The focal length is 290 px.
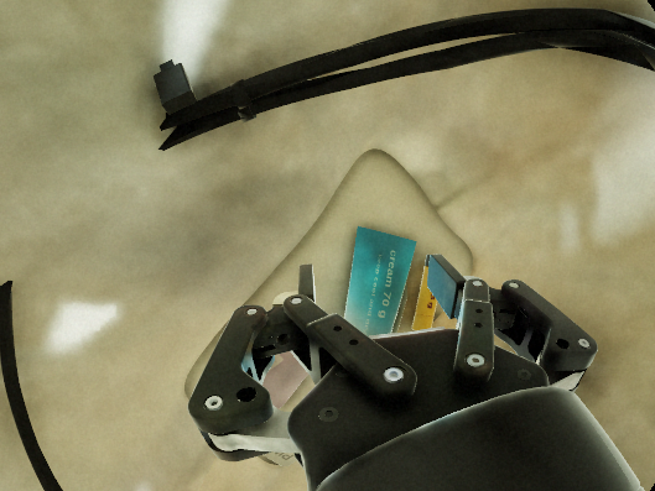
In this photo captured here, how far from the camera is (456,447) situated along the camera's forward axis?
33 millimetres

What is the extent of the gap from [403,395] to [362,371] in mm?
13

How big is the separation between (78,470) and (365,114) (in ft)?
0.740

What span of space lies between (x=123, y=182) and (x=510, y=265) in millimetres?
225

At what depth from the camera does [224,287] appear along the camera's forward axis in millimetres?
162

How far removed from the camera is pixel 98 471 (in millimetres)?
74

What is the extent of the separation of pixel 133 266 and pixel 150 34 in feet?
0.248

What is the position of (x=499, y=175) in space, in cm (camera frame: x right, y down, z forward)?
(9.8, -4.0, 14.0)

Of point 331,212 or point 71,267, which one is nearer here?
point 71,267

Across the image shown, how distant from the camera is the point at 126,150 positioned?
5.9 centimetres

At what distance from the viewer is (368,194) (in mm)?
230

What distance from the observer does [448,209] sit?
0.691 ft

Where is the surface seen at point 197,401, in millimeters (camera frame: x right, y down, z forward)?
(-36, 44, 66)

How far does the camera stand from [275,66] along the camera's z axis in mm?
78

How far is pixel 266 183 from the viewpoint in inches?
4.80

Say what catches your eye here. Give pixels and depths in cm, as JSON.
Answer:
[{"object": "tube", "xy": [384, 259], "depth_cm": 21.4}]

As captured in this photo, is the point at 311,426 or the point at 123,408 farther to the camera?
the point at 123,408

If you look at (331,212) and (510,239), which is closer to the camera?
(510,239)
